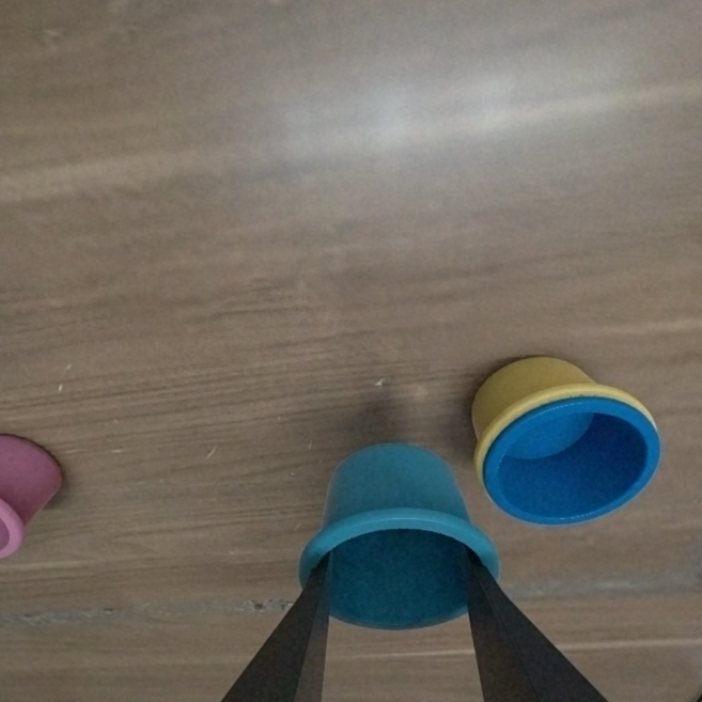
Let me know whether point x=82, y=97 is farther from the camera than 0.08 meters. Yep.
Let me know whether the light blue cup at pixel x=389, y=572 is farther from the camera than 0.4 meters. Nope.
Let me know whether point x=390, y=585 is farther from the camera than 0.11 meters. Yep.
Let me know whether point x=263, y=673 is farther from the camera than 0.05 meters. Yep.
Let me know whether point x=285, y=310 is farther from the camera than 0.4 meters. Nope.
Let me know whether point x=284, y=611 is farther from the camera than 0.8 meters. Nope.
